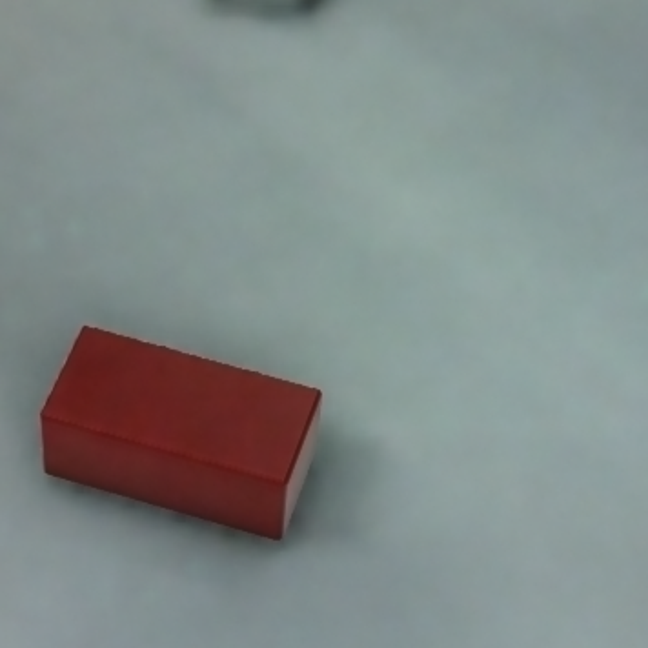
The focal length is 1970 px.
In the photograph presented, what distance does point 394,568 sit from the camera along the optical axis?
0.304 metres

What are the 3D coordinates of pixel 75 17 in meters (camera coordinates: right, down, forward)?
(-0.048, -0.059, 0.380)

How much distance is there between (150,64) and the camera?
37.3cm

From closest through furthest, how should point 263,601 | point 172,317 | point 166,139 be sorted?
1. point 263,601
2. point 172,317
3. point 166,139

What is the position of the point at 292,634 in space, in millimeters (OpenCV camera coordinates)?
(-5, 47, 295)

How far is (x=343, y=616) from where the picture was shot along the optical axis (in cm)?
29.8

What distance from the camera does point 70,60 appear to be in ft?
1.221

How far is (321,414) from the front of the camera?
0.322 meters

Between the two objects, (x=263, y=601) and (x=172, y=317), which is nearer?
(x=263, y=601)

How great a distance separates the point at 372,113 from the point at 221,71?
0.098 feet

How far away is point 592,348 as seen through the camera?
13.20 inches

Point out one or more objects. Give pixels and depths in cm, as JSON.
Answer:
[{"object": "brick", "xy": [212, 417], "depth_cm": 30.0}]

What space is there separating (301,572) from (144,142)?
0.096m

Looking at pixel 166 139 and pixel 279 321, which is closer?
pixel 279 321

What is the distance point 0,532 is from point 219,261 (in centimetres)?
6.7

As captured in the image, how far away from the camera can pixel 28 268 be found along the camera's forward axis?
0.338 m

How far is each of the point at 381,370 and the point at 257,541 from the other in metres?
0.040

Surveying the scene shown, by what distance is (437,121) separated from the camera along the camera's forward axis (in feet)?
1.208
